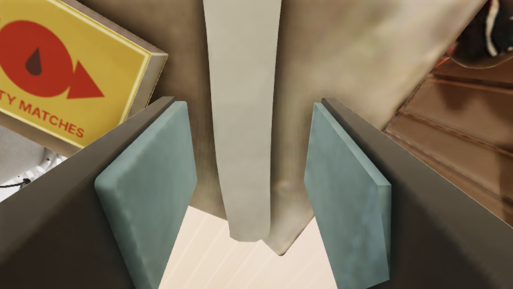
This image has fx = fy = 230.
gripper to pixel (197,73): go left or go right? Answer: Easy: left.
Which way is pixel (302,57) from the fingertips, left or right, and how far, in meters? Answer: For pixel (302,57): 0.017 m right.
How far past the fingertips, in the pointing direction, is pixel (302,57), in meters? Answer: About 0.014 m.
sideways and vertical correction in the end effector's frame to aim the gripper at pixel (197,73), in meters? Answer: You'd move 0.017 m left and 0.019 m up.
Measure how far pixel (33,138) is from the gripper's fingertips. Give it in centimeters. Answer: 7.8 cm, roughly.
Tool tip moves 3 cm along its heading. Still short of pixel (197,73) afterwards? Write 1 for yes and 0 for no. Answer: 0
